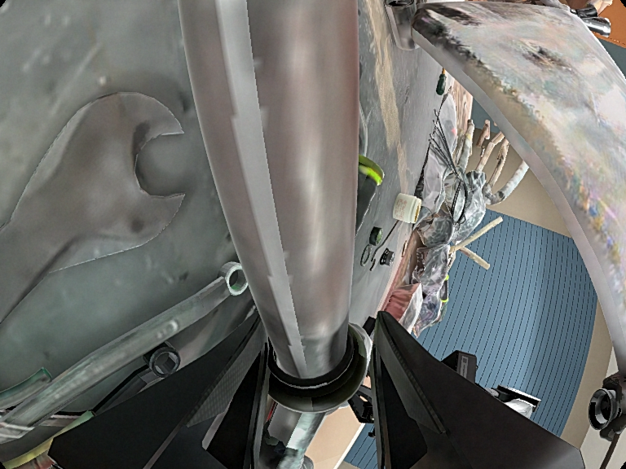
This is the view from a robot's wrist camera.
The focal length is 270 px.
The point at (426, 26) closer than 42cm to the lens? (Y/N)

Y

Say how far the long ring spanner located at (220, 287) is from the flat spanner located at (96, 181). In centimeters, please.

9.2cm

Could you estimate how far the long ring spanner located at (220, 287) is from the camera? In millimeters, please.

148mm

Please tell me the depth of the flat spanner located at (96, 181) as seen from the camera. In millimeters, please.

78mm

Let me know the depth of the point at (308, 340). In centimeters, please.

6.2cm

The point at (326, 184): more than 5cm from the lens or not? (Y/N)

N

